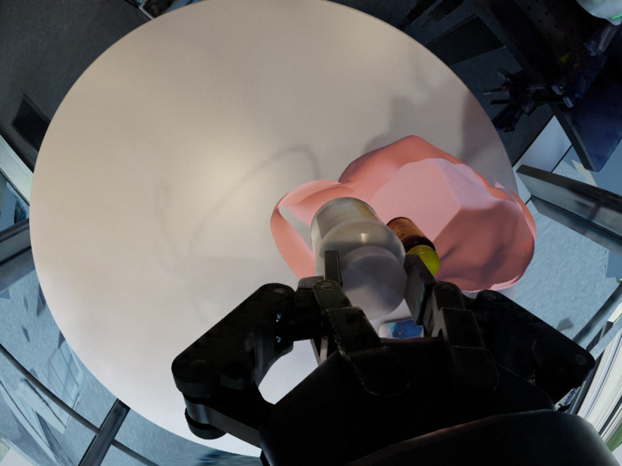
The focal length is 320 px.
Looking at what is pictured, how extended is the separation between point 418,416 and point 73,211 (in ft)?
1.82

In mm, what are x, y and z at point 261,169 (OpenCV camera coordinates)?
(-64, -82, 403)

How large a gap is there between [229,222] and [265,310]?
0.34m

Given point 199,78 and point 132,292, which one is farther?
point 132,292

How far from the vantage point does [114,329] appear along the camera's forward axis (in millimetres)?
500

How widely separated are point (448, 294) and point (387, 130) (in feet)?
1.02

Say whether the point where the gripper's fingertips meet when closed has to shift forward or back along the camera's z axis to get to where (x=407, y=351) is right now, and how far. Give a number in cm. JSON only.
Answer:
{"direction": "back", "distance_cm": 8.1}

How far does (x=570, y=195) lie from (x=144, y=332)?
1525 millimetres

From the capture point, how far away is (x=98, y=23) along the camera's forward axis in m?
1.17

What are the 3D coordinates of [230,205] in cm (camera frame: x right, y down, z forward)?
(-10.9, -3.7, 41.9)

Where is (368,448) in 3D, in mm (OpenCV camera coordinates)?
(12, 46, 57)

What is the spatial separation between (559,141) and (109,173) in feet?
6.47

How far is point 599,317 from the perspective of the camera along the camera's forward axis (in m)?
0.65

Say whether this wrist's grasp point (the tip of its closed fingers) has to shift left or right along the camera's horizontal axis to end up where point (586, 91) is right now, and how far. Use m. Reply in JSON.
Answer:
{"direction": "right", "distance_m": 0.425}

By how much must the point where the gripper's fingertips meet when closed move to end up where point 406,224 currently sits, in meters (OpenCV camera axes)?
(0.087, -0.030, 0.216)

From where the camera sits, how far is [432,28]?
1204 mm

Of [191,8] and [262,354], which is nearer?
[262,354]

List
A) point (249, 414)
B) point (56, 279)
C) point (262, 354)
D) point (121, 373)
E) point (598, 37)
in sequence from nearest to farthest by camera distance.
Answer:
point (249, 414), point (262, 354), point (598, 37), point (56, 279), point (121, 373)

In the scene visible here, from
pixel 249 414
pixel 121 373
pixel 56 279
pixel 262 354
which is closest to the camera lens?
pixel 249 414

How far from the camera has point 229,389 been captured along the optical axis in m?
0.08

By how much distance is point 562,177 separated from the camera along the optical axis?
1.07m

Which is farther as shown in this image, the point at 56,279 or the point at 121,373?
the point at 121,373

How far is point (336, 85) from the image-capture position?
36.6 centimetres

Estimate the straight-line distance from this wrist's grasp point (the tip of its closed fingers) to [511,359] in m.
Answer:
0.09

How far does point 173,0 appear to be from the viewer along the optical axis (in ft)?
2.79

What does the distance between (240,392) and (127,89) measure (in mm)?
441

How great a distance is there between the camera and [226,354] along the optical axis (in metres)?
0.08
